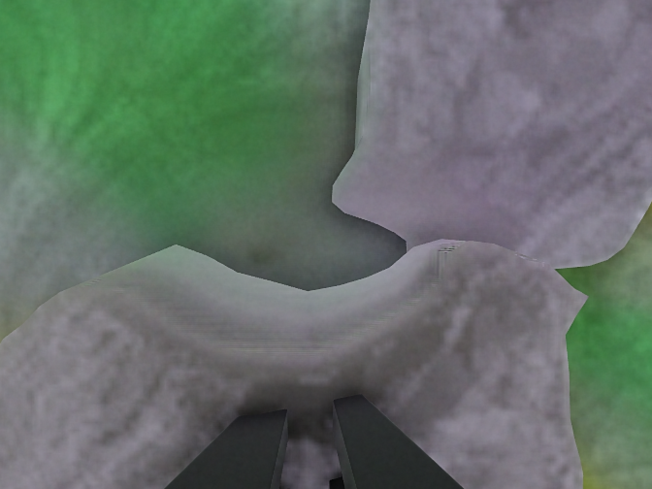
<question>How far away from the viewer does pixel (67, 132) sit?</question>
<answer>92 mm</answer>
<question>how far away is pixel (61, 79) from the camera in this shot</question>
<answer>78 mm</answer>
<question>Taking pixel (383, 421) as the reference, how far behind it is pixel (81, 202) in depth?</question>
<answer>47 mm</answer>
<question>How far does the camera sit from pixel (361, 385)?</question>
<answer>74 mm</answer>
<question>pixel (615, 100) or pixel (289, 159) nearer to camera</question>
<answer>pixel (615, 100)</answer>
